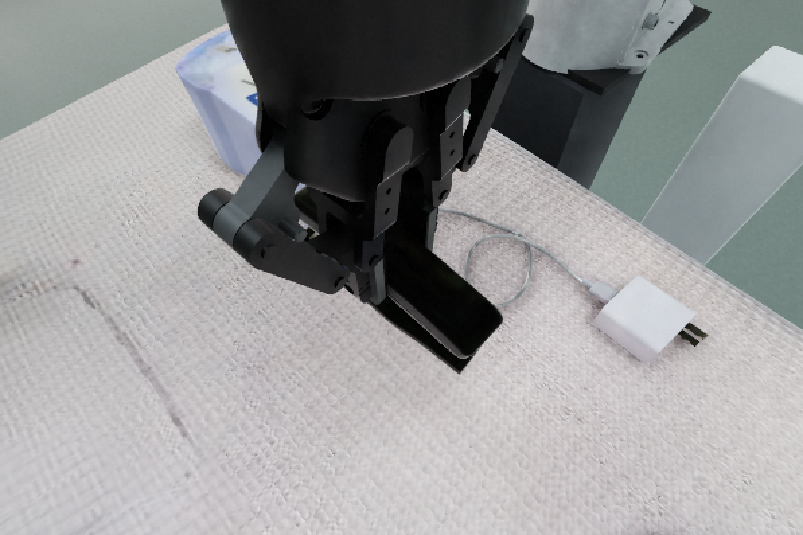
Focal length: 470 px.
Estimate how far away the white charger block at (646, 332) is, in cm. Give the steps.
Actual size: about 5.3 cm
Edge pixels: (631, 353), (673, 298)
Apparent size = sqrt((673 - 631)^2 + (353 - 298)^2) = 69 px
Distance from the camera = focal length * actual size / apparent size = 470 * 5.3 / 69 = 36.1 cm
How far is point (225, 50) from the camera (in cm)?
45.1
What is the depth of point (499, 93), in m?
0.18
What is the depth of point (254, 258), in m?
0.13
